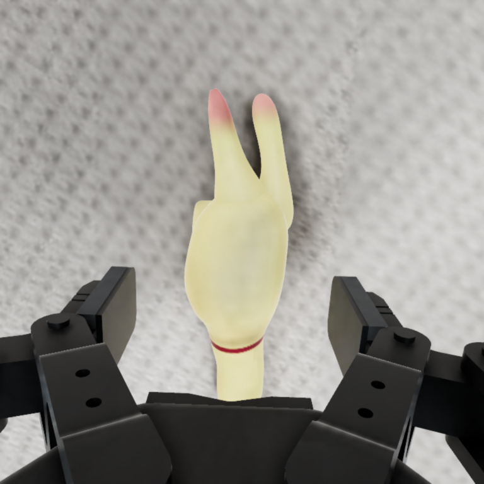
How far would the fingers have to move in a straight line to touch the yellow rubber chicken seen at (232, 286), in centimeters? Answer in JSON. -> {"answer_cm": 1.8}
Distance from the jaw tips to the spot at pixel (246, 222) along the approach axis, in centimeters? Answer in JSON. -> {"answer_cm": 2.3}
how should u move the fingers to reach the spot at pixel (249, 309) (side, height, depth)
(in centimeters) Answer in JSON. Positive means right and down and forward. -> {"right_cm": 0.6, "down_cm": 1.3, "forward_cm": 2.0}
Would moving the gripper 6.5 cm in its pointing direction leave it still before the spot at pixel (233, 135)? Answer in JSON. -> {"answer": false}
